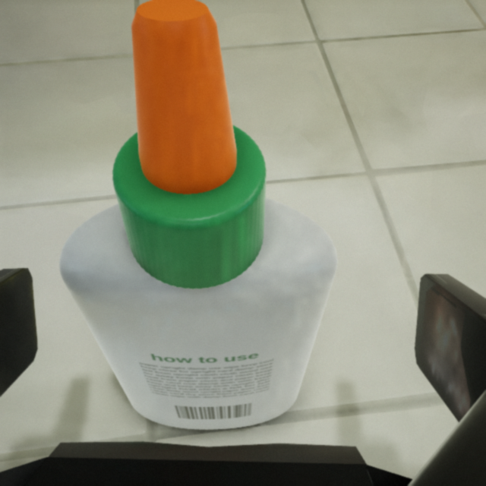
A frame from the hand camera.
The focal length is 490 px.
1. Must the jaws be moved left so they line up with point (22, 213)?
yes
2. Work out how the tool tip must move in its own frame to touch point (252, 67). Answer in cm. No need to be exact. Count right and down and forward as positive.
1, -8, 19
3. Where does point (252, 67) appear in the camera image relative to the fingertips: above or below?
above
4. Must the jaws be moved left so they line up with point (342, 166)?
no
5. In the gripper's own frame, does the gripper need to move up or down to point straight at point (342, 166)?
up
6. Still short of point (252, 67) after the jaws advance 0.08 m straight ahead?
yes
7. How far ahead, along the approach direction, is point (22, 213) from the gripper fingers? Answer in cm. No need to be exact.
11
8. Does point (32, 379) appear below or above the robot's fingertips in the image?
below
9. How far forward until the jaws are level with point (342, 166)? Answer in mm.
128
